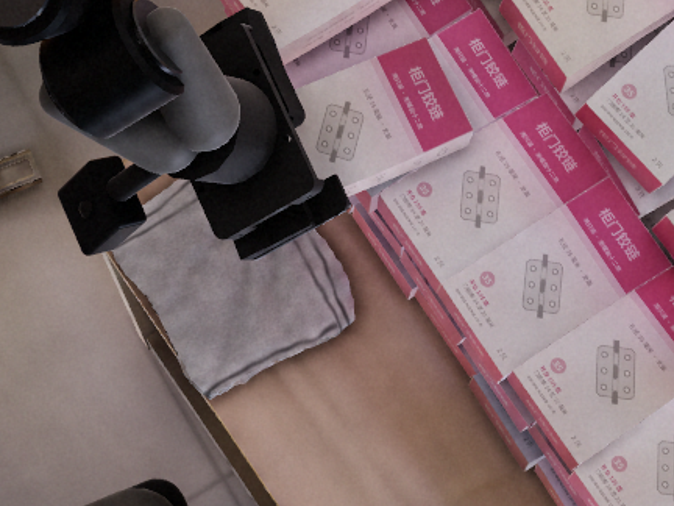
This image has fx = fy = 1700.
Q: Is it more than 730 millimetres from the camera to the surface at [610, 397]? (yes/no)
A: Yes.
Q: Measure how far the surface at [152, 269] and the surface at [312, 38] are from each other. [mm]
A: 184 millimetres.
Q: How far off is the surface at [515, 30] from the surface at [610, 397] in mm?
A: 232 millimetres.
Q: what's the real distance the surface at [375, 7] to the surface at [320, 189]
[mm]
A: 176 millimetres.
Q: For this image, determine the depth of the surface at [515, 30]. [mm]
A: 1038 millimetres.
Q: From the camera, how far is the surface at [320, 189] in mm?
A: 898 millimetres.
